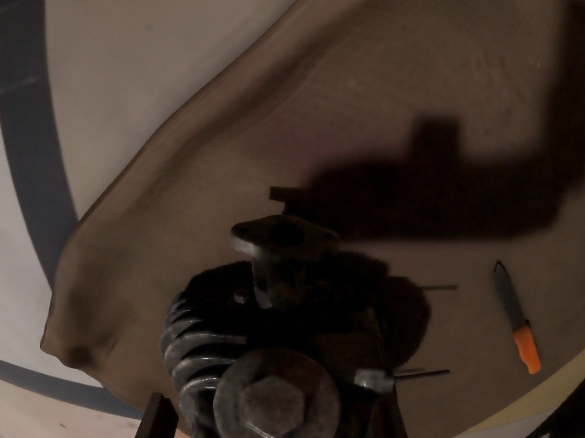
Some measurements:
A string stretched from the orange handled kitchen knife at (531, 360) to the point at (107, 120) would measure 0.431m.
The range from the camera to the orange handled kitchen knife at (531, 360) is 0.259m.
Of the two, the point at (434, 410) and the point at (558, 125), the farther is the point at (434, 410).
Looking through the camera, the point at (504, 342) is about 0.255m away.
